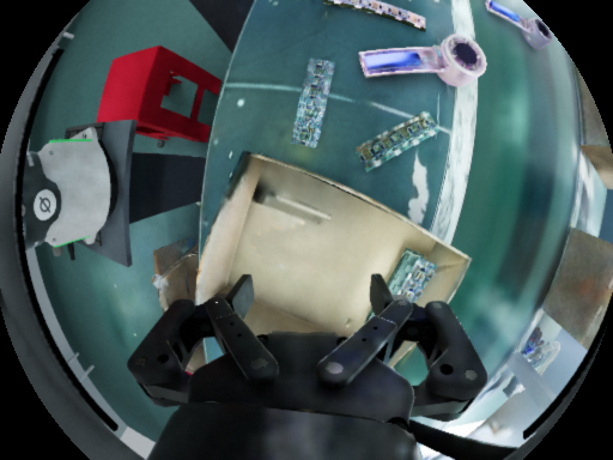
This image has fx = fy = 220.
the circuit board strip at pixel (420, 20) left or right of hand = Right
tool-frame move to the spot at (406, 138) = 107 millimeters to the right / 127 millimeters up / 99 millimeters forward
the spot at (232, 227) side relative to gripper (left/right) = Left
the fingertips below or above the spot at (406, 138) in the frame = Below
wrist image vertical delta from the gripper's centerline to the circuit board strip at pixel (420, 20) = 320 millimeters up
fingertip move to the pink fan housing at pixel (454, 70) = 162 millimeters to the right / 215 millimeters up / 62 millimeters forward
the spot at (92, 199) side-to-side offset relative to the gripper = 290 millimeters to the left
